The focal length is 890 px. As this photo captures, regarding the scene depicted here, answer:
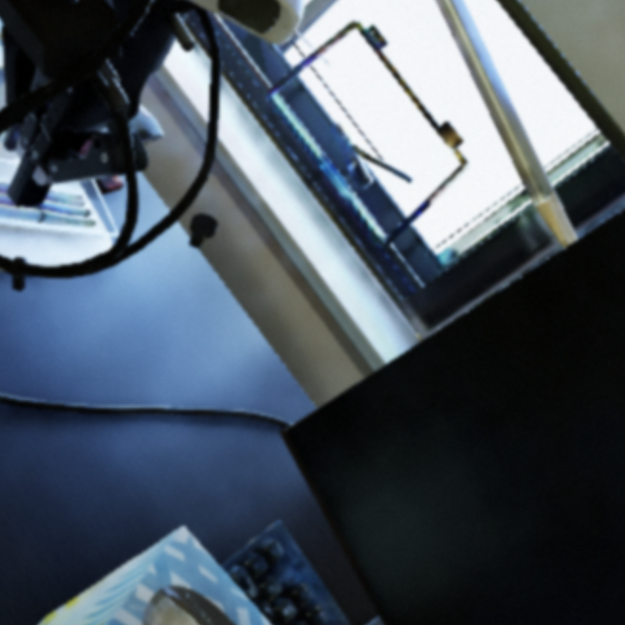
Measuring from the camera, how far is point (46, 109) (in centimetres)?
51.0

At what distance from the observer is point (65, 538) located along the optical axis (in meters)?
0.58

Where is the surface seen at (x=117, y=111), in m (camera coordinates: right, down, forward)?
(-0.083, -0.085, 0.371)

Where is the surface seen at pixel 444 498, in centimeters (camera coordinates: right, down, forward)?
(8.9, 12.6, 60.7)

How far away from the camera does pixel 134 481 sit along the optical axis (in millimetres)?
656

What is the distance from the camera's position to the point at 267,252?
1040mm

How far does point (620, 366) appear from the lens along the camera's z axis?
0.56m

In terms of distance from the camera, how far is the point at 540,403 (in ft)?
1.90

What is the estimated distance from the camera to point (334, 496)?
644 mm

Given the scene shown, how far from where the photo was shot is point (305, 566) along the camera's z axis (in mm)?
691

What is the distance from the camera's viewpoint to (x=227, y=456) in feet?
2.50

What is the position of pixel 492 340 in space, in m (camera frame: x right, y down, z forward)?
(0.118, 0.018, 0.594)
